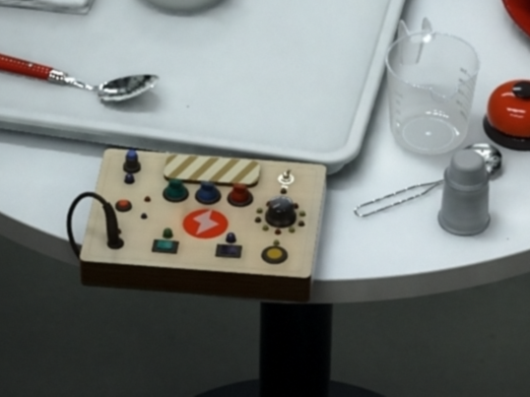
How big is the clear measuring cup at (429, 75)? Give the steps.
Real span ≈ 10.9 cm
Opposite edges: (415, 151), (438, 31)
Apparent span = sqrt((438 - 415)^2 + (151 - 31)^2) = 122 px
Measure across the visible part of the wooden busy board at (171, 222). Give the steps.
Real span ≈ 19.6 cm
Opposite edges: (89, 216), (319, 234)
Apparent span = sqrt((319 - 89)^2 + (234 - 216)^2) = 231 px
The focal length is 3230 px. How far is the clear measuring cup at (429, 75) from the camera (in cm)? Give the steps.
Distance from the camera = focal length * real span / apparent span = 3230 * 10.9 / 122 = 288.6 cm
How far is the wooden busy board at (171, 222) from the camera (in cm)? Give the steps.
Distance from the camera = focal length * real span / apparent span = 3230 * 19.6 / 231 = 274.1 cm
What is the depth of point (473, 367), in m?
3.73
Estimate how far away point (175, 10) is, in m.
3.01
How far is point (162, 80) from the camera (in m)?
2.93
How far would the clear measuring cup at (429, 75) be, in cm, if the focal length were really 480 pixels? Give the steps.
Distance from the camera = focal length * real span / apparent span = 480 * 10.9 / 122 = 42.9 cm
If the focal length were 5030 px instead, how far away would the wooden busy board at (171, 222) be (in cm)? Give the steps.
Distance from the camera = focal length * real span / apparent span = 5030 * 19.6 / 231 = 426.8 cm
